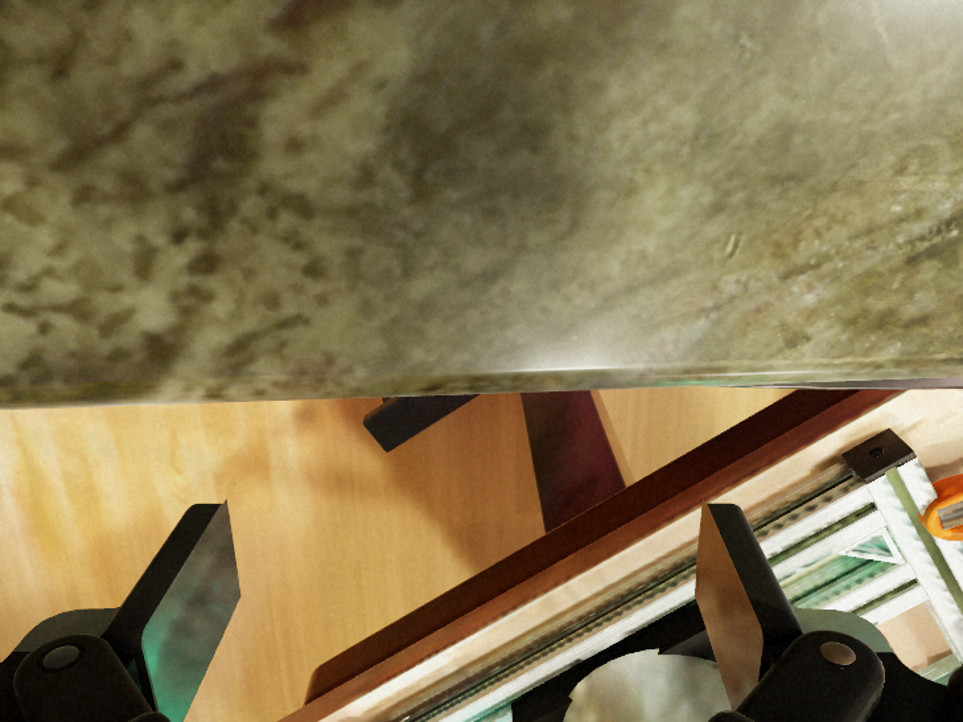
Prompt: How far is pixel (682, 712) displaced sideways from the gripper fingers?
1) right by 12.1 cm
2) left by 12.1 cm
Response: 1

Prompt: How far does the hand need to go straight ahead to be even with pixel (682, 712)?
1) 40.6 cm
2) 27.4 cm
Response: 2

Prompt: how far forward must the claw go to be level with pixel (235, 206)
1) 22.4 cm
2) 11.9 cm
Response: 1

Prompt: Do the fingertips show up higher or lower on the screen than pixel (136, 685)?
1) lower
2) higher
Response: 2

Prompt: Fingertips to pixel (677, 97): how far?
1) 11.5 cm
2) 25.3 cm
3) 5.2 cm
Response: 2

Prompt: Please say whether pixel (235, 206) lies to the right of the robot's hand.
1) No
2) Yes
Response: 1

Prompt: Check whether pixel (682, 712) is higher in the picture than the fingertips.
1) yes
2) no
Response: 2

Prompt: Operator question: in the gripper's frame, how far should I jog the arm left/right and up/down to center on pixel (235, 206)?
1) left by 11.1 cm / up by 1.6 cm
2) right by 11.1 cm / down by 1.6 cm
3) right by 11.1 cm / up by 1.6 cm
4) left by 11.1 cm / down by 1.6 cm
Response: 1

